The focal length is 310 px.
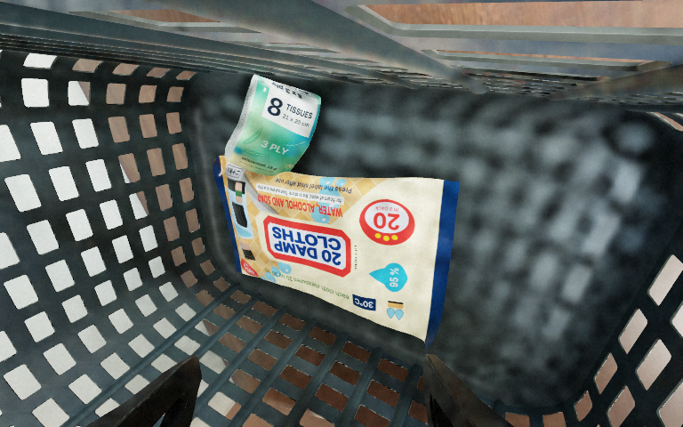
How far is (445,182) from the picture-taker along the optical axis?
197 millimetres

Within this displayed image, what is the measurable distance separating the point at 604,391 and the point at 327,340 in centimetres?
27.0

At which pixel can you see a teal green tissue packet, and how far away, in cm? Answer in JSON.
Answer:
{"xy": [259, 139], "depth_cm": 22.0}

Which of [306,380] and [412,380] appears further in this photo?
[306,380]

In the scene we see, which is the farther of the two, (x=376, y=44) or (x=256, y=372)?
(x=256, y=372)

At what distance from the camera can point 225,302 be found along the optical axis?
33.5 centimetres

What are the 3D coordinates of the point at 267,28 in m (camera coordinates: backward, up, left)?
(-0.022, 0.013, 0.005)

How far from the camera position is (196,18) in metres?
0.293

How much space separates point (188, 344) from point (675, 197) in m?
0.576

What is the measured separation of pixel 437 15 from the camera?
20.4 centimetres

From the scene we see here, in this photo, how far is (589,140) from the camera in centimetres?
16.9

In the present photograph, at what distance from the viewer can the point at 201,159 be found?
0.314 metres

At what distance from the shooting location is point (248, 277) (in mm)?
360

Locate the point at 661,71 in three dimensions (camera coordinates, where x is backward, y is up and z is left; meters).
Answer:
(-0.036, 0.017, -0.037)

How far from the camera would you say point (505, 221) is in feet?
0.675

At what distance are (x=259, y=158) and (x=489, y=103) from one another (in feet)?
0.521

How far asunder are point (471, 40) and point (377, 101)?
19.4cm

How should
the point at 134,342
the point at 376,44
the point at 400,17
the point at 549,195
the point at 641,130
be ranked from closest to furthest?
the point at 376,44 < the point at 641,130 < the point at 549,195 < the point at 400,17 < the point at 134,342
